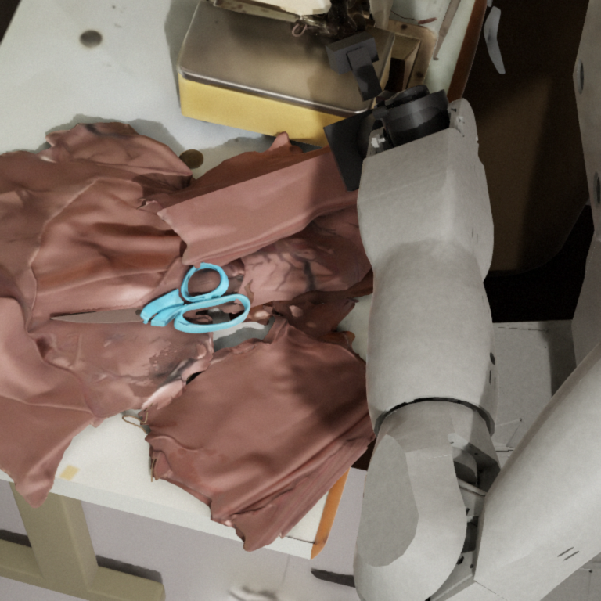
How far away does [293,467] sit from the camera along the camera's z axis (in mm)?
1699

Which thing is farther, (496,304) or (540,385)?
(496,304)

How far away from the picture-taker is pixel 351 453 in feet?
5.64

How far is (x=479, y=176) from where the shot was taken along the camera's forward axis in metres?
1.54

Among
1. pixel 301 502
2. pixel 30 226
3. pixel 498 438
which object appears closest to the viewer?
pixel 301 502

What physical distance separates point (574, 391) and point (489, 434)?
6.15 inches

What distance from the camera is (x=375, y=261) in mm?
1478

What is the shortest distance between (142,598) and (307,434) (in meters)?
0.77

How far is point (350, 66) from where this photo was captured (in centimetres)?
168.5

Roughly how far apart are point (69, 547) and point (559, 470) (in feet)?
3.83

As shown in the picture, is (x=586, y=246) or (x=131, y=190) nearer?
(x=131, y=190)

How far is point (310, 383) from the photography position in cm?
174.7

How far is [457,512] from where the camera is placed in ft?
4.21

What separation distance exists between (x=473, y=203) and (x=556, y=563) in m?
0.37

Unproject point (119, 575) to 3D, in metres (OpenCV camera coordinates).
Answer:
(-0.246, 0.373, 2.420)

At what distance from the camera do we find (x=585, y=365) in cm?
124.5

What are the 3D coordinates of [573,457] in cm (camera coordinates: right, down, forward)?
(18.7, 10.7, 122.1)
